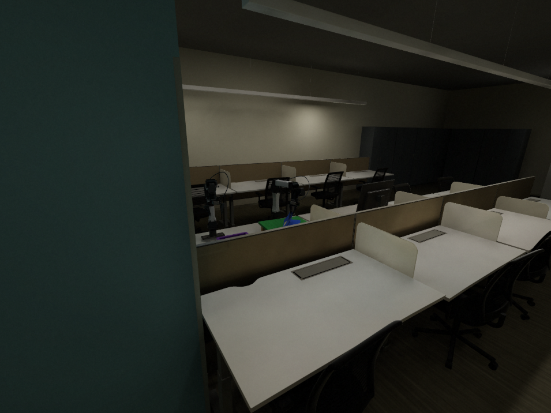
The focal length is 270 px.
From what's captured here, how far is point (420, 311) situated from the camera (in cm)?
152.1

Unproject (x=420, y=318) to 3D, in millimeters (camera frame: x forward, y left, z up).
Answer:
(2591, -1446, -1122)

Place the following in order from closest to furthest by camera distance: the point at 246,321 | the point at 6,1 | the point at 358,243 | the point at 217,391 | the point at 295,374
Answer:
1. the point at 6,1
2. the point at 295,374
3. the point at 246,321
4. the point at 217,391
5. the point at 358,243

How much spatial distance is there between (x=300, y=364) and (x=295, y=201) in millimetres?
1310

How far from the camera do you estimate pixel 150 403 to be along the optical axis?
1385mm

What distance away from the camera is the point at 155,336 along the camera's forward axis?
1.308 meters

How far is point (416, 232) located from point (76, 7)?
2.986 metres

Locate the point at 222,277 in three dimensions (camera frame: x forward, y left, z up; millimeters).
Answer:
(1721, 339, -465)

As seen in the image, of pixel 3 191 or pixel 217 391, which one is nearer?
pixel 3 191

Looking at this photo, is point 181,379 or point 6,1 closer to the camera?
point 6,1

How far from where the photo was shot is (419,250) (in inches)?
92.24

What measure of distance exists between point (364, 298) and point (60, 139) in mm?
1667

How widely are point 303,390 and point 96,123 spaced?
1.555 meters

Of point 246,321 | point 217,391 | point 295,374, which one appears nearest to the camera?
point 295,374

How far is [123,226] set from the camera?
1.118 meters

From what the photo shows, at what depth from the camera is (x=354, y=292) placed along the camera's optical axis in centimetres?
167.6

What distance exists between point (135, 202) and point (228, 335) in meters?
0.773

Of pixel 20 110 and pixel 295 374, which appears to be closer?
pixel 20 110

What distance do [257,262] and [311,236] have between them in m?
0.478

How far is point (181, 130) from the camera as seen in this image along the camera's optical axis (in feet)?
3.744

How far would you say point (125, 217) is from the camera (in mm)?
1115

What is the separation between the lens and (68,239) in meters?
1.034

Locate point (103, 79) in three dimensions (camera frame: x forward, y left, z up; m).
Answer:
(0.972, 0.615, 0.454)
